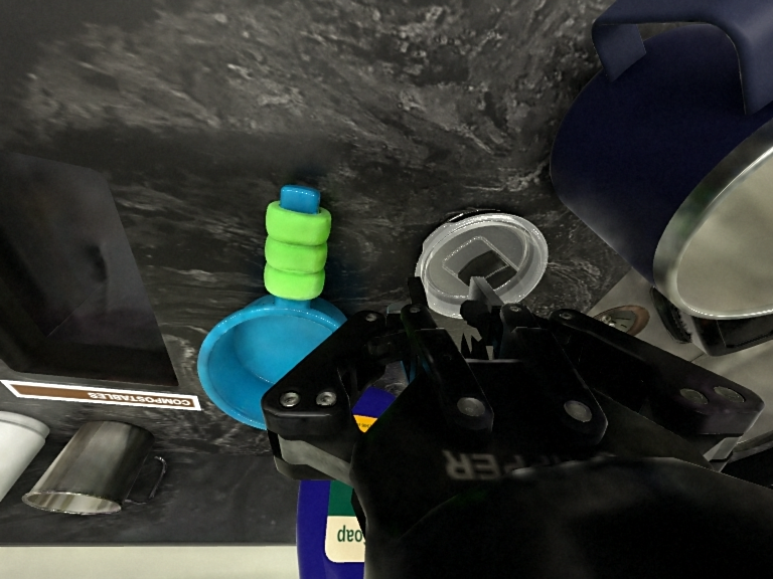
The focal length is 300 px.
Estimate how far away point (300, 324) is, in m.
0.242
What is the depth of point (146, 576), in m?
0.347
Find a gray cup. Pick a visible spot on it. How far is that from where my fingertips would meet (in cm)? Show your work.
Where the fingertips would meet: pixel (443, 292), depth ≈ 17.2 cm
Gray cup: pixel (108, 456), depth ≈ 33.4 cm
Ahead = object depth - fingertip depth = 33.4 - 17.2 = 16.2 cm
Right of the fingertips ≈ -34.6 cm
Down from the fingertips ≈ 18.7 cm
Distance = √(ahead² + right² + down²) = √(16.2² + (-34.6)² + 18.7²) = 42.5 cm
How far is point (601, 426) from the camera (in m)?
0.067
